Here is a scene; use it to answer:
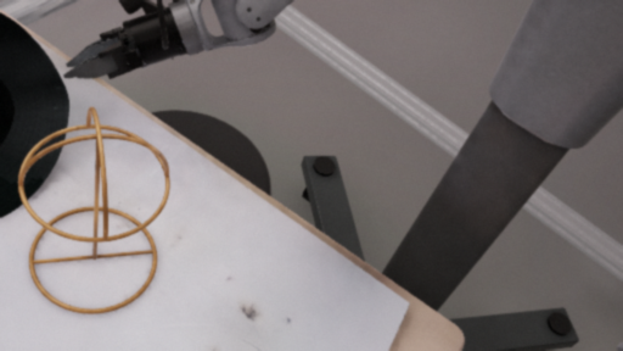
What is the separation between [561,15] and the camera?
2.660 ft

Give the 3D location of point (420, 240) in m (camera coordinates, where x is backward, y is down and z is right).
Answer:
(-1.187, 0.108, 0.180)

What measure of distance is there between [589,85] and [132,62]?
1.859 ft

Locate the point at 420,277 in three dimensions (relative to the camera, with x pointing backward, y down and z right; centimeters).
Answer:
(-124.2, 17.6, 18.8)

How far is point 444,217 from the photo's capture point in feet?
3.69

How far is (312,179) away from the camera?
1.77 meters

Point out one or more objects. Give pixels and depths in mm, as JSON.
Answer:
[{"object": "gold wire hat stand", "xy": [136, 140], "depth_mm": 779}]

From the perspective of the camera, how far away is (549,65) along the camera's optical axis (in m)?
0.86

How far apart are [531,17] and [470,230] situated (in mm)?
378

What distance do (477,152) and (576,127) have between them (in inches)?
6.21

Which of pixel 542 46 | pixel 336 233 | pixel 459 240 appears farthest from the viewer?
pixel 336 233

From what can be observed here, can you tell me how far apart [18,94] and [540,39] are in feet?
2.25

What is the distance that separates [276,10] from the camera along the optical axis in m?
0.97

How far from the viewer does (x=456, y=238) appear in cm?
113.7

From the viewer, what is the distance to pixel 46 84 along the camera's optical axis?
98.3 cm

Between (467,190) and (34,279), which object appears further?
(467,190)

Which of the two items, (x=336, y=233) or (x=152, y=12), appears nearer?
(x=152, y=12)

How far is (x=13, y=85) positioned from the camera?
0.97 meters
